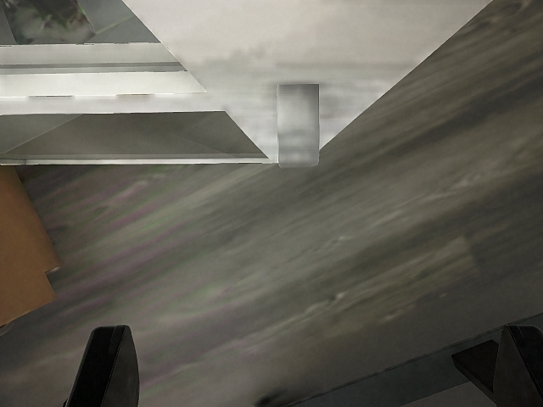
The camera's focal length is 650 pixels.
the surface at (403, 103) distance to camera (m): 1.40
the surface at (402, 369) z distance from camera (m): 1.33
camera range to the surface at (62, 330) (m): 1.43
